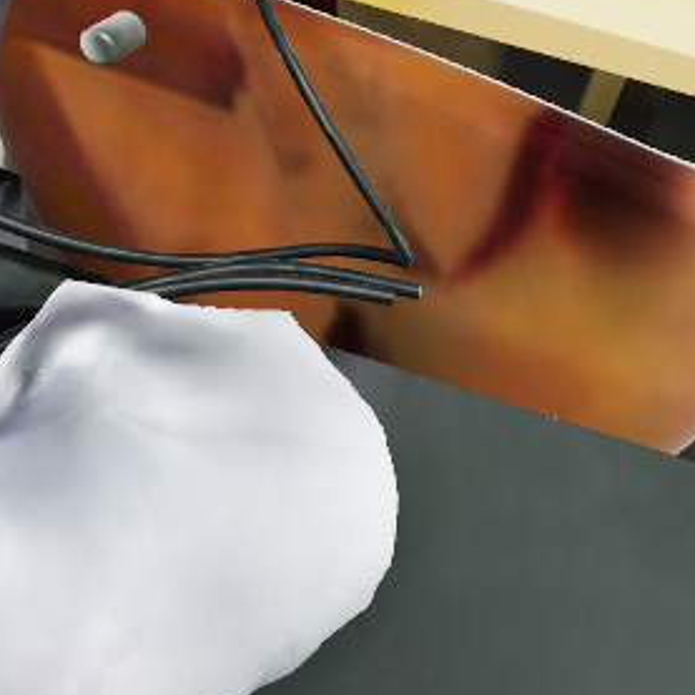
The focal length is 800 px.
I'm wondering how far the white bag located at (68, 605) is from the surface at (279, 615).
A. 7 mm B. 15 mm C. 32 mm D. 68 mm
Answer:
C. 32 mm
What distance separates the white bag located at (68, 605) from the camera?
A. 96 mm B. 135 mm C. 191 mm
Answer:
B. 135 mm
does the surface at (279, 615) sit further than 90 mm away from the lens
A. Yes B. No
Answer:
A. Yes
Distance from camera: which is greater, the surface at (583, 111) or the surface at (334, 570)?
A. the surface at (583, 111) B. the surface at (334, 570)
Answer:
A. the surface at (583, 111)
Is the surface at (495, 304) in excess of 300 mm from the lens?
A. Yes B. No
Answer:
A. Yes
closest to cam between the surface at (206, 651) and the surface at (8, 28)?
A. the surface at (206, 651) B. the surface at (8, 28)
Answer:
A. the surface at (206, 651)
